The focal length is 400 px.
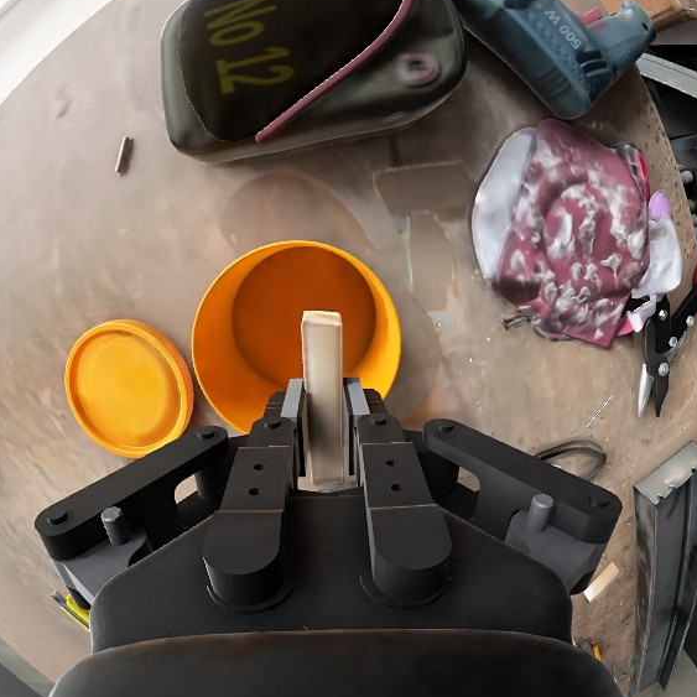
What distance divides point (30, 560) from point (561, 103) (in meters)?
0.748

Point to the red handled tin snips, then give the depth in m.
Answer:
[667, 334], 0.288 m

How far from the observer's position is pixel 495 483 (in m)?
0.087

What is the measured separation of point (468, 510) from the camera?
10.1 cm

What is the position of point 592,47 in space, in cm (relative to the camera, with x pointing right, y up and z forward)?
(17.7, 21.6, 19.4)

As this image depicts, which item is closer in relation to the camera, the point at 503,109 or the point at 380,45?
the point at 380,45

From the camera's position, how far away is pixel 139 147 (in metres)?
0.251

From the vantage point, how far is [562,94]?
0.713 ft

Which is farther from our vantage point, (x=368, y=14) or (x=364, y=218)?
(x=364, y=218)

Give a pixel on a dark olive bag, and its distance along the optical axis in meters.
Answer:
(389, 52), 0.192 meters

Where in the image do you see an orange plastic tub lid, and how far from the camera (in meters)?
(138, 404), 0.297 meters

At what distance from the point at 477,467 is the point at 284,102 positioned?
20.4cm

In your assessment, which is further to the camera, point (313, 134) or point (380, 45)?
point (313, 134)

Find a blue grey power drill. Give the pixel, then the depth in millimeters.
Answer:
[568,76], 203 millimeters

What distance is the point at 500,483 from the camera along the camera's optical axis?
86mm

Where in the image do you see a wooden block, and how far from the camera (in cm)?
(322, 450), 14.7 cm

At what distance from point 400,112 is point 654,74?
4.339ft

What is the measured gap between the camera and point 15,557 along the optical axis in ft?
1.181

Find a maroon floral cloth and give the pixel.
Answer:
(570, 213)

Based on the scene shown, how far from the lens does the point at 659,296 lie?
0.272 m

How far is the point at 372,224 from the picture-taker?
277 mm

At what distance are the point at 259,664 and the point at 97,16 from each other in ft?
1.373

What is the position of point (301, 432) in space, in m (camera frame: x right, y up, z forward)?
(-0.014, -0.026, 0.120)
